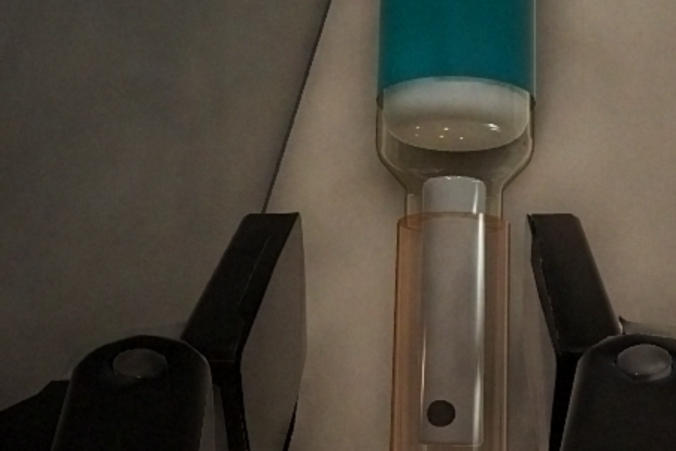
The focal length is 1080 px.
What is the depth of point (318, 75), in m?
0.179
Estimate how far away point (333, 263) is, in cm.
16.9
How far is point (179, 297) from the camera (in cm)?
15.8
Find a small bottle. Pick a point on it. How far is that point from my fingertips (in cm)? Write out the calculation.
Where the fingertips would meet: pixel (414, 278), depth ~ 14.2 cm
Small bottle: pixel (436, 15), depth ~ 15.0 cm
Ahead = object depth - fingertip depth = 15.0 - 14.2 = 0.8 cm
Right of the fingertips ~ 0.3 cm
Down from the fingertips ~ -3.6 cm
Straight-line distance = sqrt(ahead**2 + right**2 + down**2) = sqrt(0.8**2 + 0.3**2 + (-3.6)**2) = 3.7 cm
